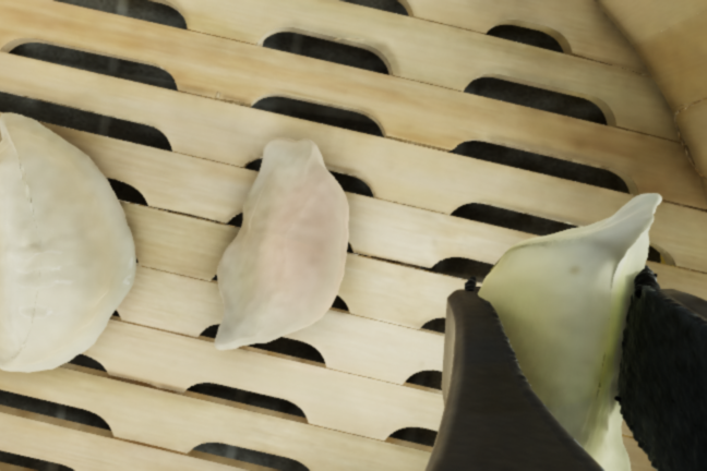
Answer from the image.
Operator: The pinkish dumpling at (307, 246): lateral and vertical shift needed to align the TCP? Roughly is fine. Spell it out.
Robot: Left: four centimetres, then up: zero centimetres
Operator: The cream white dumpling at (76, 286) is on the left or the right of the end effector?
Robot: Left
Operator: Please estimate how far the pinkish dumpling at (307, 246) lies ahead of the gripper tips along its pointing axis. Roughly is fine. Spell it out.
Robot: Three centimetres
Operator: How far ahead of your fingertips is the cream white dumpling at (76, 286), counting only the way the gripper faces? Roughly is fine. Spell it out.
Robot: Three centimetres
